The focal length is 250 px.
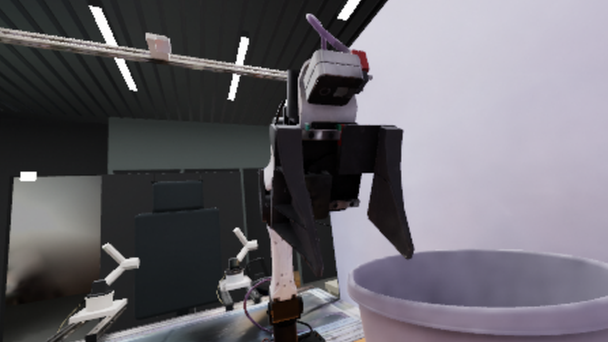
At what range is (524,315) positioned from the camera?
14.2cm

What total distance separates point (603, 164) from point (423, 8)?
0.48 meters

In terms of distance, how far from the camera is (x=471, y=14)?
0.49 m

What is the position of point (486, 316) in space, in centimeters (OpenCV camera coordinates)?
(11.7, 9.3, 14.8)

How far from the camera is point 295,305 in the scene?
0.61 meters

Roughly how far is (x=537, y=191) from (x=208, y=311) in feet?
3.86

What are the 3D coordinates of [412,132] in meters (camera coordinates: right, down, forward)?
(0.285, -0.097, 0.630)

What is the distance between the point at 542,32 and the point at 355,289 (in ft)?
1.62

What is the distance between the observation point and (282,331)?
0.61 metres

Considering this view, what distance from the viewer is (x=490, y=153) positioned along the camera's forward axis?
45.6 cm

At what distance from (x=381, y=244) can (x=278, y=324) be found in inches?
14.63

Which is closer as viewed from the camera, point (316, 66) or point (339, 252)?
point (316, 66)

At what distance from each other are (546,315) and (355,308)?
2.736 feet

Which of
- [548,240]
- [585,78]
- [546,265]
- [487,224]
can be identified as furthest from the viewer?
[487,224]

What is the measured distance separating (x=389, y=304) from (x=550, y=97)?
0.43 metres

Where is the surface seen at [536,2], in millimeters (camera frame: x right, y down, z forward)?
(378, -272, 392)

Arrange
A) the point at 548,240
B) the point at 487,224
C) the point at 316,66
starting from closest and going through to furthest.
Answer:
1. the point at 316,66
2. the point at 548,240
3. the point at 487,224

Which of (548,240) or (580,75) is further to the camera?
(548,240)

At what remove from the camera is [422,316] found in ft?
0.55

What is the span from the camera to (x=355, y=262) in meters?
0.88

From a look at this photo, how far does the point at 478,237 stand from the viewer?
47.6cm

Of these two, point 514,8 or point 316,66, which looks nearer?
point 316,66

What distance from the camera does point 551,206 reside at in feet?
1.22
